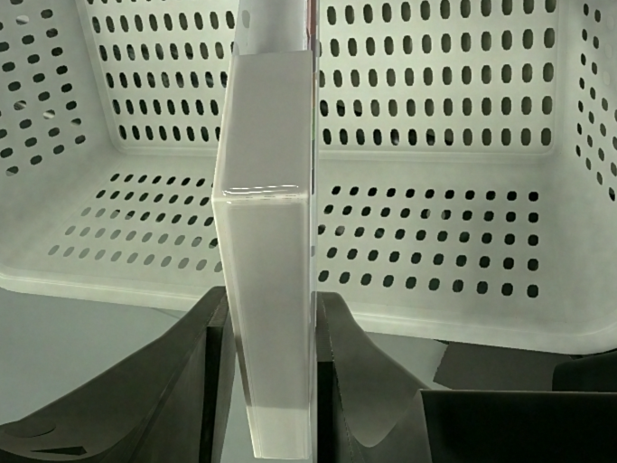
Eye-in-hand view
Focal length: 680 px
If I'm looking through this camera, how far away is the flat rectangular pack seen at (279,344)?
=> 12.0 centimeters.
Under 12 centimeters from the camera, the grey plastic basket seen at (602,307)?
=> No.
The surface at (435,308) — depth?
=> 28.1 centimeters.
Depth reading at the surface at (508,238)?
=> 36.1 centimeters.
How much distance lies between the flat rectangular pack seen at (279,344) and the grey plastic basket seen at (602,307), point to point?
=> 18.2 centimeters.
